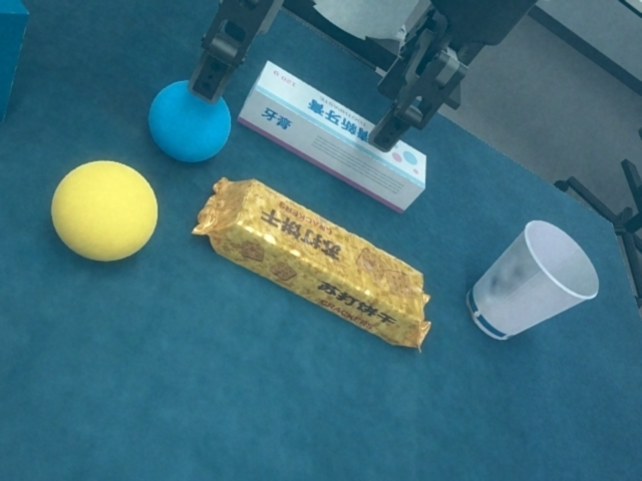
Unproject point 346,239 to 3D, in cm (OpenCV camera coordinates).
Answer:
(2.0, 0.0, 47.5)

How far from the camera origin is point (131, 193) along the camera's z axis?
36.1 centimetres

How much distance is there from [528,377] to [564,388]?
0.150 ft

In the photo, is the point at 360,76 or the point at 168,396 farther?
the point at 360,76

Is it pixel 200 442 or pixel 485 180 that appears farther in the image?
pixel 485 180

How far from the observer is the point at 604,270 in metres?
0.76

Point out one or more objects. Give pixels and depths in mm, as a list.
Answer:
- white cup [544,262]: 566 mm
- blue ball [172,118]: 446 mm
- yellow ball [100,210]: 350 mm
- gold cookie pack [256,225]: 433 mm

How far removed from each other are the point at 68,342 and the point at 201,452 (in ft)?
0.32

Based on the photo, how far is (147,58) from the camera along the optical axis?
546mm

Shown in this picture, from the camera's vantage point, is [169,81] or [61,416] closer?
[61,416]

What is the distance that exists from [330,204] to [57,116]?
235 mm

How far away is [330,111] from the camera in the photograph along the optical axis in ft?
1.88

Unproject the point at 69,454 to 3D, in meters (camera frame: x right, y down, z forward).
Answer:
(-0.128, 0.110, 0.313)

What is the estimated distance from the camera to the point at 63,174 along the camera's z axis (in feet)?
1.38

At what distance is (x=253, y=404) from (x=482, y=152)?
0.52 meters

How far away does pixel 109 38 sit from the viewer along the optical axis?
1.758 ft

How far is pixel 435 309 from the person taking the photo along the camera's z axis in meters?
0.54

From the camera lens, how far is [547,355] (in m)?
0.58
